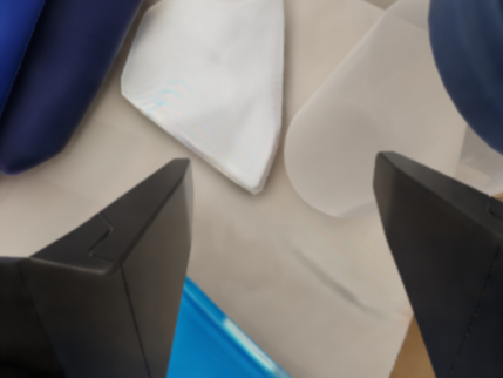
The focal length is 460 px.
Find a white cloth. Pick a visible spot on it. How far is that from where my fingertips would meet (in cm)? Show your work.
Where the fingertips would meet: pixel (284, 175), depth ≈ 11.1 cm
White cloth: pixel (190, 36), depth ≈ 28.1 cm
Ahead = object depth - fingertip depth = 28.1 - 11.1 = 17.0 cm
Right of the fingertips ≈ -3.9 cm
Down from the fingertips ≈ -8.2 cm
Distance = √(ahead² + right² + down²) = √(17.0² + (-3.9)² + (-8.2)²) = 19.3 cm
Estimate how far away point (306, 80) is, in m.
0.31
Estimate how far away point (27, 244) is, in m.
0.27
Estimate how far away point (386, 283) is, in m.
0.29
